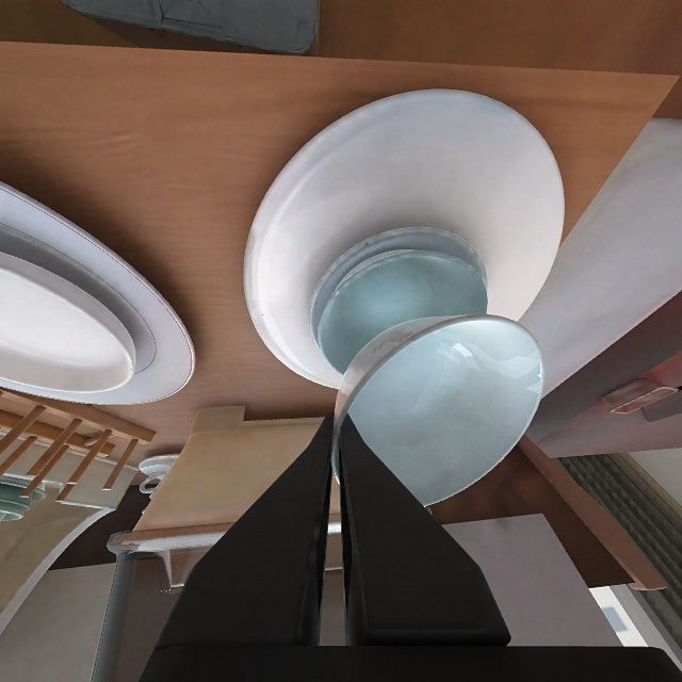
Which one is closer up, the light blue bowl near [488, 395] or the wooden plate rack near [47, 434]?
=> the light blue bowl
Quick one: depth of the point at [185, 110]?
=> 12 centimeters
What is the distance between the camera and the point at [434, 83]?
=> 12 centimeters
